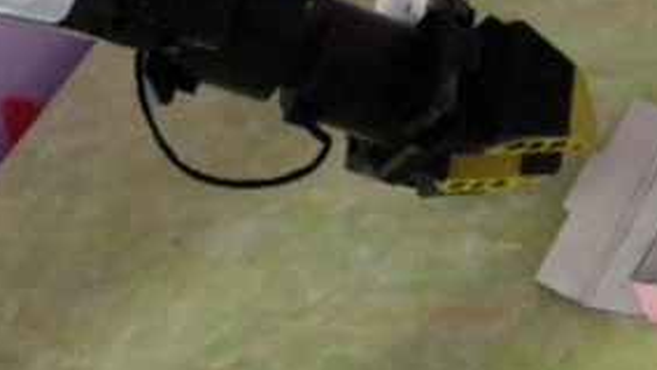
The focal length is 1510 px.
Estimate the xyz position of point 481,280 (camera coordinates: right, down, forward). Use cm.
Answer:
(7.4, 4.6, 73.5)

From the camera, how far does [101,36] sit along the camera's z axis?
0.580m

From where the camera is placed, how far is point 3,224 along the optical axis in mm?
944

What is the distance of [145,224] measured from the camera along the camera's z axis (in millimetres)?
882

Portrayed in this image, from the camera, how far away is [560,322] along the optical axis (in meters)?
0.695

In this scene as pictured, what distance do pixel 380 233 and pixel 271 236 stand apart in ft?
0.225

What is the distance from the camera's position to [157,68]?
0.647 m

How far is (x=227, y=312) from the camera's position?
2.610 ft

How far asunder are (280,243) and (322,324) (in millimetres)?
75

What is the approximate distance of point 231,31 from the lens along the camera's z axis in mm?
640

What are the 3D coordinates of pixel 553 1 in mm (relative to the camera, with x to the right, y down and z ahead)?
(132, -108, 877)

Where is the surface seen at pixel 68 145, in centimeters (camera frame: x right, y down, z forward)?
(-16.8, -2.6, 98.0)

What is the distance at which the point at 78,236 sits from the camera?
35.50 inches

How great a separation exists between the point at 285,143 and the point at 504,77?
240 millimetres

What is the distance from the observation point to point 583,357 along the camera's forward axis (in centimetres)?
67.4
